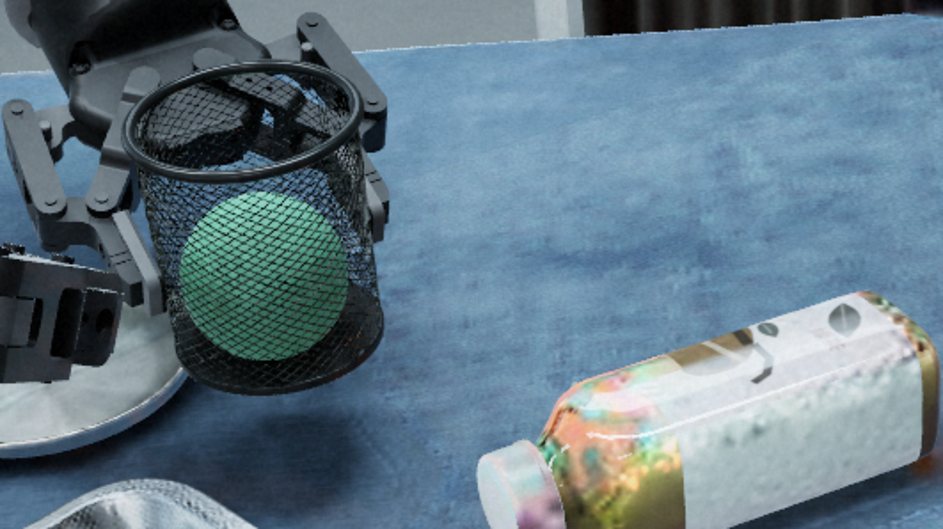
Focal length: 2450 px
- How wide does the hand have to open to take the drink bottle at [792, 400]? Report lengths in cm. Round it. Spell it out.
- Seven centimetres.
- The drink bottle at [792, 400] or the black mesh pen cup bigger?
- The drink bottle.
- What distance is the black mesh pen cup from the camera at? Report lengths in cm. Round it. Spell it out.
- Ninety-four centimetres.
